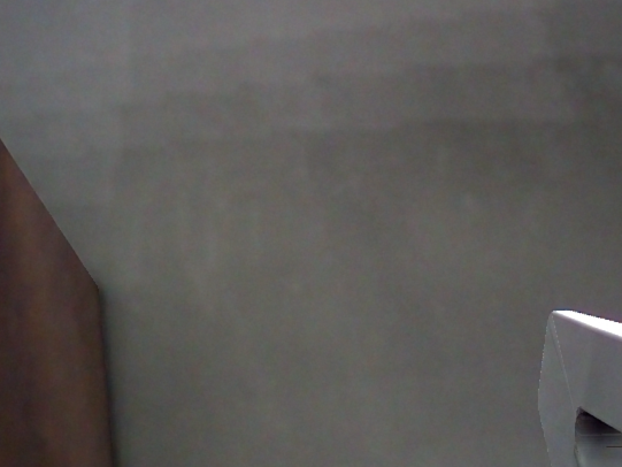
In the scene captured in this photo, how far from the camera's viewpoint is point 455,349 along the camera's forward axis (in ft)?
2.861

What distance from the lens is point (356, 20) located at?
1.061 metres

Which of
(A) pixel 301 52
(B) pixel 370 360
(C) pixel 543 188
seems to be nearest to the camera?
(B) pixel 370 360

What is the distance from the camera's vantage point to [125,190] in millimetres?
979

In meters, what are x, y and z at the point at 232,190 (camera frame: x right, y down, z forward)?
(-0.081, -0.044, 0.969)

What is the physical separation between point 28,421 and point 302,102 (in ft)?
1.658

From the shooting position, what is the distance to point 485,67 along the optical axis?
1.018m

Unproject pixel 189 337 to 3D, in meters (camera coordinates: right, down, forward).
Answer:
(-0.116, 0.099, 0.897)

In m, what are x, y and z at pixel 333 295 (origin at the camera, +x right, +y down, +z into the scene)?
(0.022, 0.059, 0.906)

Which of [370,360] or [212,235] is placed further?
[212,235]

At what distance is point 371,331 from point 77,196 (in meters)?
0.342

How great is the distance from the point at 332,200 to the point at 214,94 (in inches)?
7.42

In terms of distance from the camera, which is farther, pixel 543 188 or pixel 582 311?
pixel 543 188

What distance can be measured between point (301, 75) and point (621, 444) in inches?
37.16

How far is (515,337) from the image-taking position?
0.873m

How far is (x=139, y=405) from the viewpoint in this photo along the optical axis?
0.868 meters

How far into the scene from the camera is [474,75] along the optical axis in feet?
3.326

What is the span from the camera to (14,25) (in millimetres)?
1097

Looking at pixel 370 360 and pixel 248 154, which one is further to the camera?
pixel 248 154

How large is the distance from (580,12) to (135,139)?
0.504 meters

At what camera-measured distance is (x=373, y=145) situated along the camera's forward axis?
98.2 centimetres

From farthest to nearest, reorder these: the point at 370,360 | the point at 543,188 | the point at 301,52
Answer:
the point at 301,52
the point at 543,188
the point at 370,360

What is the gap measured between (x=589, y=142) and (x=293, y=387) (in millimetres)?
391
